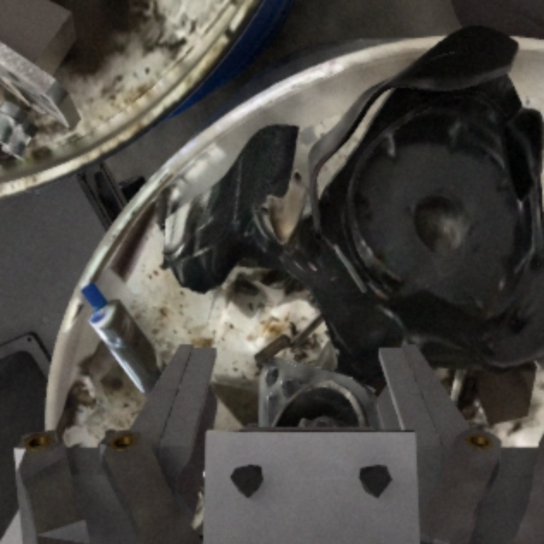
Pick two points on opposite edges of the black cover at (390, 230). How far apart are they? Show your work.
Physical span ~ 21.8 cm
Endpoints: (182, 287), (541, 189)
Apparent span = sqrt((541 - 182)**2 + (287 - 189)**2) = 372 px
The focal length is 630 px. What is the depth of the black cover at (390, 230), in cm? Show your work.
Depth = focal length * physical span / apparent span = 630 * 21.8 / 372 = 36.9 cm
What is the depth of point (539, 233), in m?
0.353
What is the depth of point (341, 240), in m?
0.368
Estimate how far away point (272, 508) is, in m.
0.080
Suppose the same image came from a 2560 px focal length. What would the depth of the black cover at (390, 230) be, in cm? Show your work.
Depth = focal length * physical span / apparent span = 2560 * 21.8 / 372 = 150.0 cm
